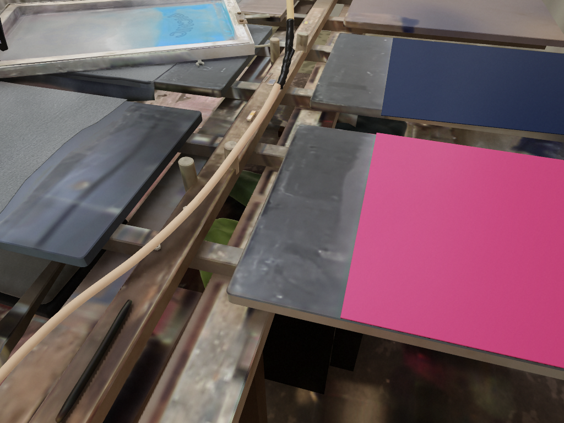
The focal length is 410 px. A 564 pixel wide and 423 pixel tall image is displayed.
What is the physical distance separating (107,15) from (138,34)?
0.20 m

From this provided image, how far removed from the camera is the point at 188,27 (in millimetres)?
1149

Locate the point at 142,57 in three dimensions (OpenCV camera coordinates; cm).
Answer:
(-33.2, -36.6, 96.6)

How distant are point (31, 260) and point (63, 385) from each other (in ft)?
4.09

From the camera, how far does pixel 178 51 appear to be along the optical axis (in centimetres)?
97.4

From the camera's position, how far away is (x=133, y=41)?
3.536 ft

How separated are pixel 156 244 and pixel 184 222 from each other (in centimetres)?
6.9

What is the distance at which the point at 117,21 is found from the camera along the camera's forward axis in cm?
119.2

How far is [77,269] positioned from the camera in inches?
59.09

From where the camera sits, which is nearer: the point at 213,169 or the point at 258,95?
the point at 213,169

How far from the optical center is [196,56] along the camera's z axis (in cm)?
99.0

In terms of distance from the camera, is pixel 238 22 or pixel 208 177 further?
pixel 238 22

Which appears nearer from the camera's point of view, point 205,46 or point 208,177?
point 208,177

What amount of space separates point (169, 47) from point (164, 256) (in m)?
0.67

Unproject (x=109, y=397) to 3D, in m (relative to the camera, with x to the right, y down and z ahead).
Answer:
(-0.171, 0.184, 0.403)

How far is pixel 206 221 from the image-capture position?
0.58 m

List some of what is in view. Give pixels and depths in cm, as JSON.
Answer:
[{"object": "beige hose", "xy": [101, 282], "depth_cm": 47.1}, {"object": "cylindrical pin", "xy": [183, 162], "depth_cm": 60.7}]

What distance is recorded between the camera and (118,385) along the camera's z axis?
1.368 ft
